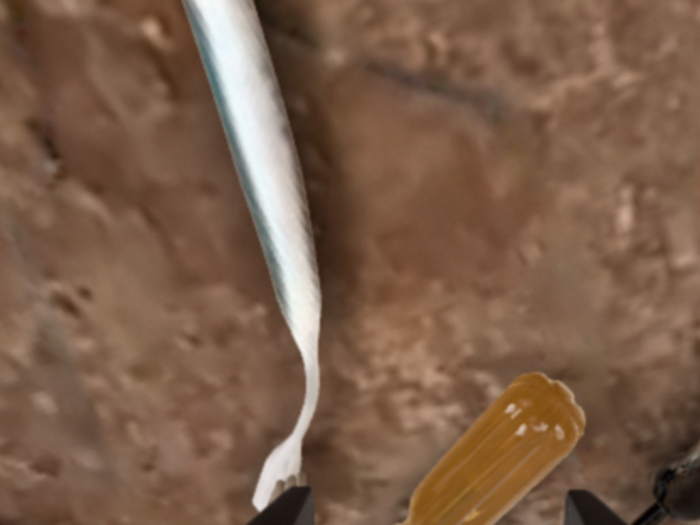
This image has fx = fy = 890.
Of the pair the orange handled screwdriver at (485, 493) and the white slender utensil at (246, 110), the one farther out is the orange handled screwdriver.
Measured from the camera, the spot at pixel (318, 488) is 20.2 cm away.
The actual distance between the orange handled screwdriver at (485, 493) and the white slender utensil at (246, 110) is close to 8.7 cm.
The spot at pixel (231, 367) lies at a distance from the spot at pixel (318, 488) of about 3.9 cm.
